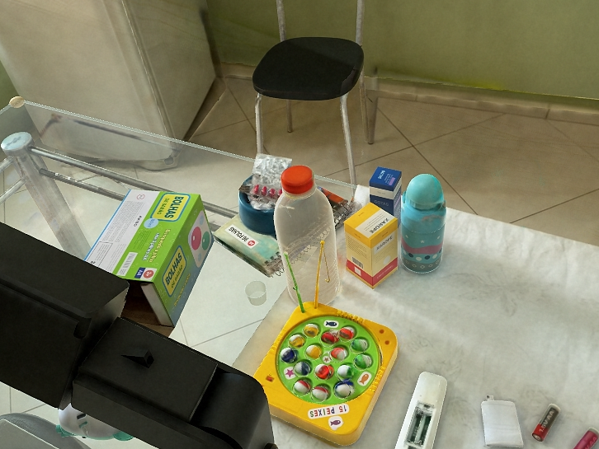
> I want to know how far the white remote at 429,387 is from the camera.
74.9 cm.
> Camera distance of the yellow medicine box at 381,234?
83.1 cm.
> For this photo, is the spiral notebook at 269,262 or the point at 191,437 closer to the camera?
The point at 191,437.
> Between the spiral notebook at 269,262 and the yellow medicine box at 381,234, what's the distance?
20.6 cm.
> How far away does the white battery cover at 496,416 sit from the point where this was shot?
72.4 cm.
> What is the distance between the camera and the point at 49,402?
48.1 cm.
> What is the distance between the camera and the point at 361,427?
72.9 cm.
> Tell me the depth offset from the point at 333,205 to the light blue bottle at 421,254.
-14.3 cm.
